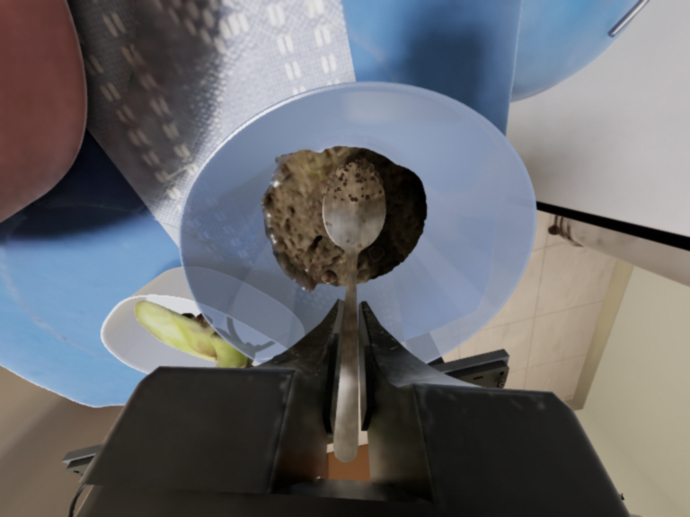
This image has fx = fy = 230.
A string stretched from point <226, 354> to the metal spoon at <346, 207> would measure 133 mm.
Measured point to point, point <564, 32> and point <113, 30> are 526 mm apart.
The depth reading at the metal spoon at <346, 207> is 156 mm.
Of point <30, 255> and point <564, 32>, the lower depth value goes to point <30, 255>.
